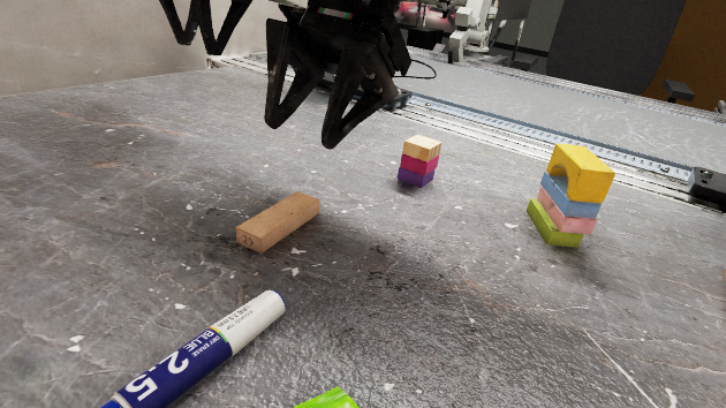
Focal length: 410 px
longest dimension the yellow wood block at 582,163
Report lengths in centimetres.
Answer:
The overall length of the yellow wood block at 582,163 works out to 6.3cm.
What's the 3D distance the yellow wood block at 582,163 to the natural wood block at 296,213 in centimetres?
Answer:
Measured in 3D, the distance from the yellow wood block at 582,163 to the natural wood block at 296,213 is 23.8cm.
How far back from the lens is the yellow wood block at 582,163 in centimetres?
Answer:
The distance from the camera to the yellow wood block at 582,163 comes out to 33.7cm.
